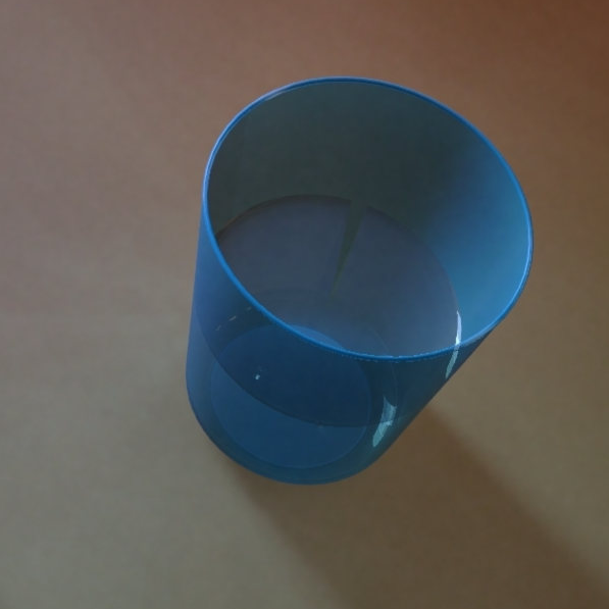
- So how far away from us is point <187, 109> in this picture? A rough figure will do. Tell me briefly.
- The scene depth at point <187, 109> is 69 cm.
- For this image, determine the depth of the blue plastic cup at <422, 236>. A rough figure will do. Use a full sentence.
- Looking through the camera, the blue plastic cup at <422, 236> is about 63 cm away.
- Along the viewing direction, how far away is point <595, 575>? A rough figure will do. Tell me briefly.
- Point <595, 575> sits 64 cm from the camera.
- Let me know whether point <478, 477> is farther from the camera than 100 cm. Answer yes or no.
- No
